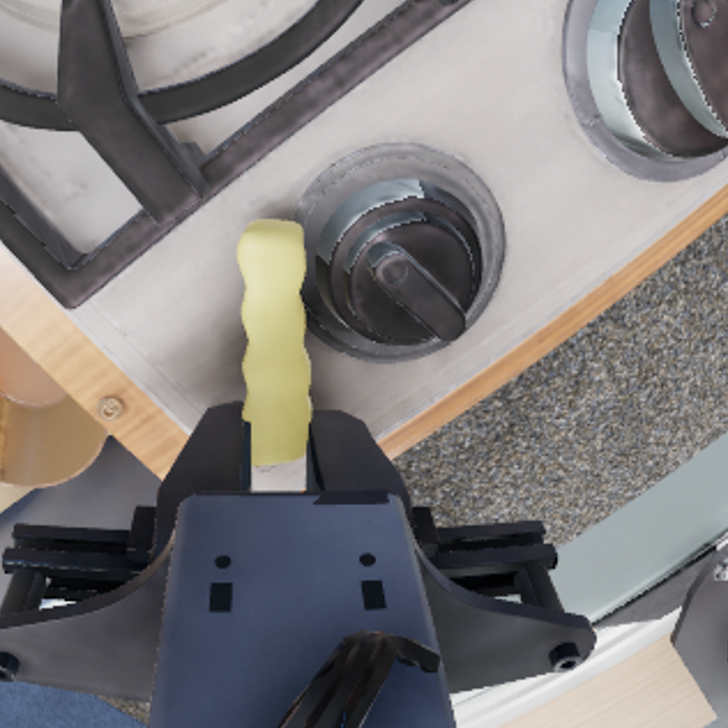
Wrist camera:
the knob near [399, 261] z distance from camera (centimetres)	12.1
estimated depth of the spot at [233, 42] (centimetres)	11.9
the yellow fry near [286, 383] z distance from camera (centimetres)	13.5
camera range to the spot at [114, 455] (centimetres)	26.8
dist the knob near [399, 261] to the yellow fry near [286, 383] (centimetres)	3.4
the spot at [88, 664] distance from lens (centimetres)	9.1
